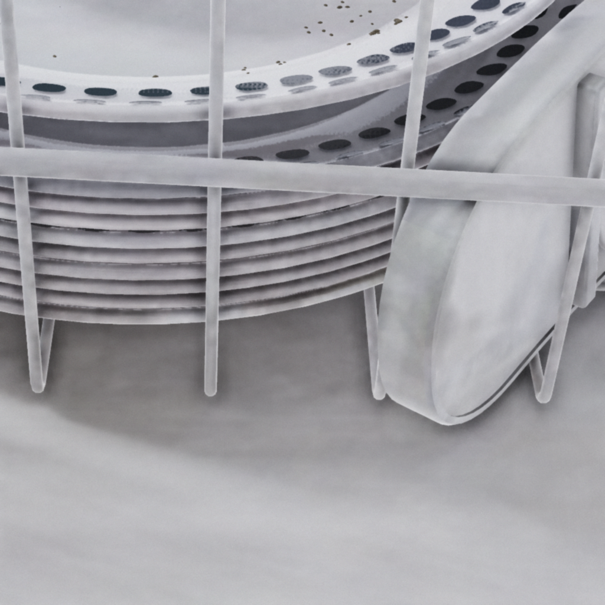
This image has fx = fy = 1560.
- Which would the camera see as farther away: the white dish rack at column 217, row 177 or the surface at column 56, row 439? Reply in plain English.
- The surface at column 56, row 439 is further.
- Estimate the camera's range to the surface at column 109, row 212. In cm, please. Reply in plain English.
- The surface at column 109, row 212 sits about 37.6 cm away.
- How far is the surface at column 38, row 24 from where the picture was taken? In cm, please. Reply in plain English.
- That's 41.9 cm.
- I'd like to know the distance between the surface at column 56, row 439 and the white dish rack at column 217, row 177. In cm, please. Reply in plain English.
- That's roughly 10.0 cm.
- does the surface at column 419, row 417 sit further than 100 cm away from the lens
True or false?
- False.
- Along the viewing direction, how far away is the surface at column 280, row 152? In cm, please. Reply in plain English.
- Estimated at 39.5 cm.
